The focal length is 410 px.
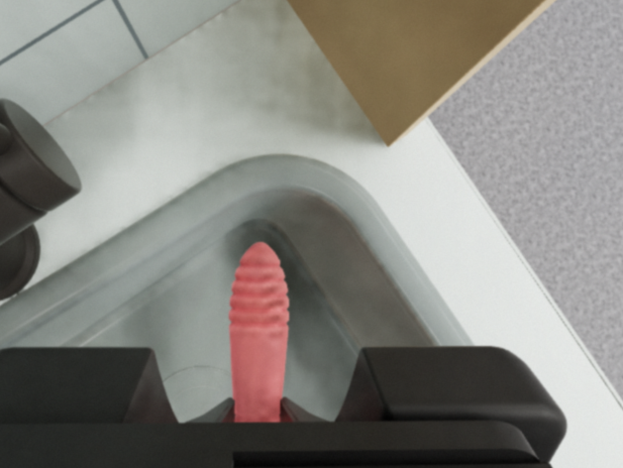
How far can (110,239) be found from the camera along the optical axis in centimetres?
13.7

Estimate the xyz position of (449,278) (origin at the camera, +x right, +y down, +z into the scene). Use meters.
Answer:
(0.049, 0.017, 0.156)

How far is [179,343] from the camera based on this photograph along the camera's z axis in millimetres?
202

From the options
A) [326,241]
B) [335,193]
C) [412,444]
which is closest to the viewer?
[412,444]

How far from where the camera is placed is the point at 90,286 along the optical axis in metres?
0.14

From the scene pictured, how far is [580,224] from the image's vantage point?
86.7 cm

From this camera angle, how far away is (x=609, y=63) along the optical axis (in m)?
0.90

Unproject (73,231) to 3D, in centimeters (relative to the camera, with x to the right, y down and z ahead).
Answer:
(-8.5, -0.1, 14.0)

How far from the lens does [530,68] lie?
2.887ft

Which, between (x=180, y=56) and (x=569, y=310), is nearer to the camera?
(x=180, y=56)

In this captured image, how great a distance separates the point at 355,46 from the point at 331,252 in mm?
79

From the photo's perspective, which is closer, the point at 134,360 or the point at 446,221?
the point at 134,360

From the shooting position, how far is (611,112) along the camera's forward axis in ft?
2.93

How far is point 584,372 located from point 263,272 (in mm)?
123

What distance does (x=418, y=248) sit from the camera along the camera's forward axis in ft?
0.51

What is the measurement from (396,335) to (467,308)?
0.098 feet

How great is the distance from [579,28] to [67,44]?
1.05 metres
